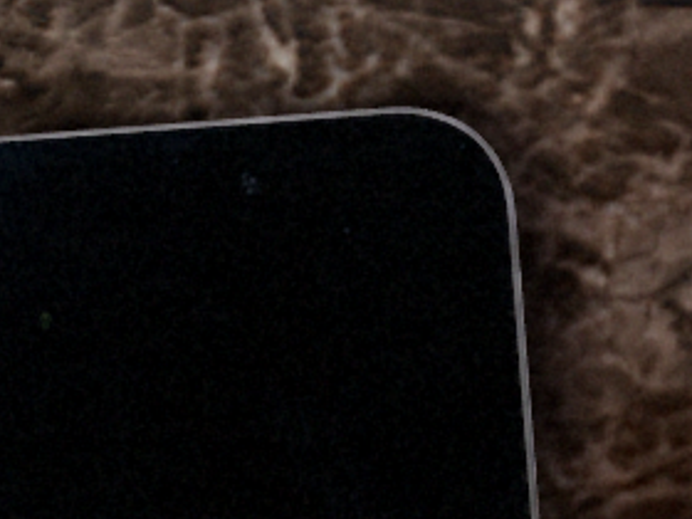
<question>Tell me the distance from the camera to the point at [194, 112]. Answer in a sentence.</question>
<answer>The point at [194, 112] appears at a camera distance of 162 mm.</answer>
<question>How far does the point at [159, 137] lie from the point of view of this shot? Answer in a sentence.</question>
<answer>In camera coordinates, the point at [159, 137] has a depth of 150 mm.</answer>
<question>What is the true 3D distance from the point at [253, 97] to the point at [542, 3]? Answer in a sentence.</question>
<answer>Taking depth into account, the point at [253, 97] and the point at [542, 3] are 36 mm apart.</answer>
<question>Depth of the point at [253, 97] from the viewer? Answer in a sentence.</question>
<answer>Measured from the camera, the point at [253, 97] is 162 mm away.</answer>
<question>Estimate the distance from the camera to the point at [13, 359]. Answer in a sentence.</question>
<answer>The camera sees the point at [13, 359] at a depth of 146 mm.</answer>
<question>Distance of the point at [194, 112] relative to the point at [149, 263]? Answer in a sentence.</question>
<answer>A straight line from the point at [149, 263] to the point at [194, 112] would be 24 mm long.</answer>
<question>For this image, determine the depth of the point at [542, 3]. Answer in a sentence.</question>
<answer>The point at [542, 3] appears at a camera distance of 164 mm.</answer>
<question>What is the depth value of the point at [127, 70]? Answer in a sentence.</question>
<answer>The point at [127, 70] lies at roughly 163 mm from the camera.</answer>
